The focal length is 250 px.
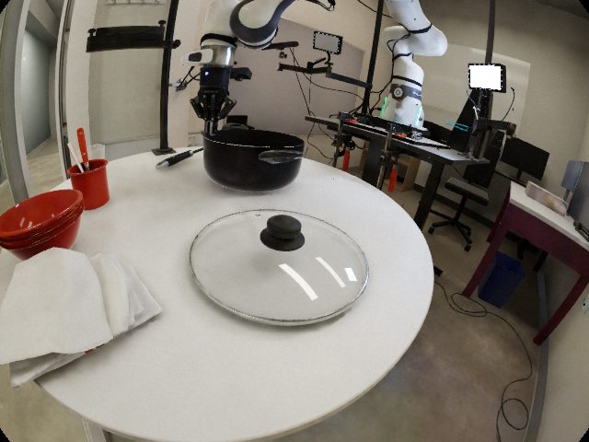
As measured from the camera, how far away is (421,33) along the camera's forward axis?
1.873 ft

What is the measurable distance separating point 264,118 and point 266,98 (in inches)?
7.84

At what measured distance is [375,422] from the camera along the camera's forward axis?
0.68m

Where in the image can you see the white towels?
[55, 295]

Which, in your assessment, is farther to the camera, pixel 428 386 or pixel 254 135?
pixel 428 386

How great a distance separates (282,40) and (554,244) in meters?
2.64

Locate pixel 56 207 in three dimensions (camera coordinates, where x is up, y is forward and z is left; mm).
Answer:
(23, 282, 402)

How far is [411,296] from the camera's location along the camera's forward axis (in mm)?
298

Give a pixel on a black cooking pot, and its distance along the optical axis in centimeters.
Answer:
[256, 160], 47.4 centimeters

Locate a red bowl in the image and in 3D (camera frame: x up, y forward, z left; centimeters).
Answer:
(43,204), at (2.7, 26.6, 42.5)

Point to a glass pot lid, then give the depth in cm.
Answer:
(282,253), 29.8 cm

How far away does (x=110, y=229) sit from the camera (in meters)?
0.33

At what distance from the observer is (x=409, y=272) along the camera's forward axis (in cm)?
34.6

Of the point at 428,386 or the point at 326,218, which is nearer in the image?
the point at 326,218

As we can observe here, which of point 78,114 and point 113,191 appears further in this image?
point 78,114

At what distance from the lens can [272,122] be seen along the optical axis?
2.30 meters

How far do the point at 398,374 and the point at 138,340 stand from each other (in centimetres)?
107.3

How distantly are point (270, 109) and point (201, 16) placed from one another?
1103 millimetres

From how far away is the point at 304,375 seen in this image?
191 mm

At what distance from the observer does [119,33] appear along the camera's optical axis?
45.7 cm

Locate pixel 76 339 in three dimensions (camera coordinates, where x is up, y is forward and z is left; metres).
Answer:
(-0.101, 0.137, 0.186)
